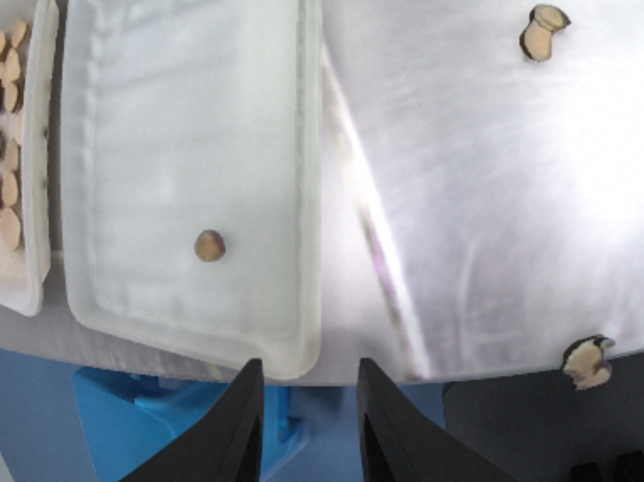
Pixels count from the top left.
what is distance of the stray slice near <584, 371> to the camera -> 11.3 cm
What depth does the camera see the white plastic tray near <205, 133> at? -> 15.0 cm
How far is the spot at pixel <555, 131> from me, looking through this camera? -> 11.0 cm
ok so the spot at pixel <478, 52> and the spot at pixel <273, 190>, which one is further away from the camera in this shot -> the spot at pixel <273, 190>
Which has more distance from the camera: the spot at pixel <345, 113> or the spot at pixel <550, 402>? -> the spot at pixel <550, 402>
If I drew a straight line from the white plastic tray near <205, 133> to the stray slice near <584, 371>, how long would it be? -> 16.4 cm
Find the depth of the spot at pixel <500, 130>. -> 11.6 cm
What is the distance between the camera and the spot at pixel <318, 330>? -> 12.9 cm
